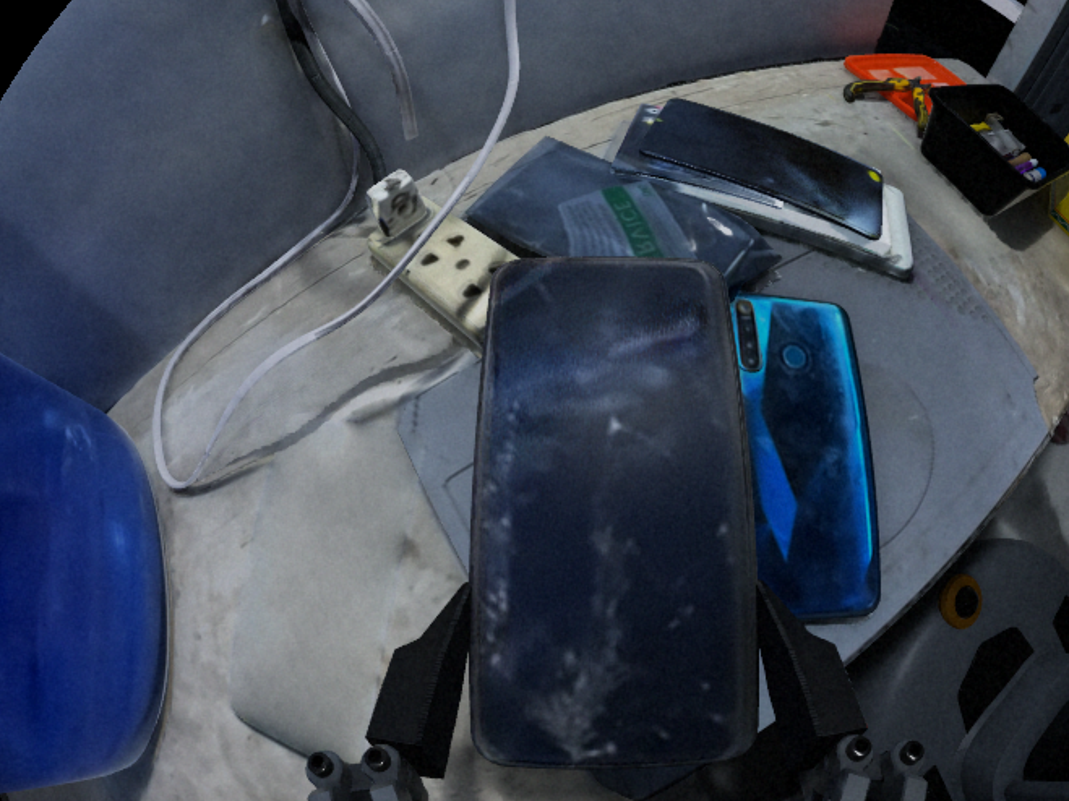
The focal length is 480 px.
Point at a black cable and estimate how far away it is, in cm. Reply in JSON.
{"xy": [302, 42], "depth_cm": 14.8}
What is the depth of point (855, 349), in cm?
22.1
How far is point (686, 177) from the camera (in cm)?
23.9
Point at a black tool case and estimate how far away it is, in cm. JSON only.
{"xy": [949, 120], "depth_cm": 23.3}
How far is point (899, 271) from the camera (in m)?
0.237
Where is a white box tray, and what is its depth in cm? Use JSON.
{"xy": [823, 224], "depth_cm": 23.4}
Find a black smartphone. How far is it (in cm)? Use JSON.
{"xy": [566, 454], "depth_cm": 14.5}
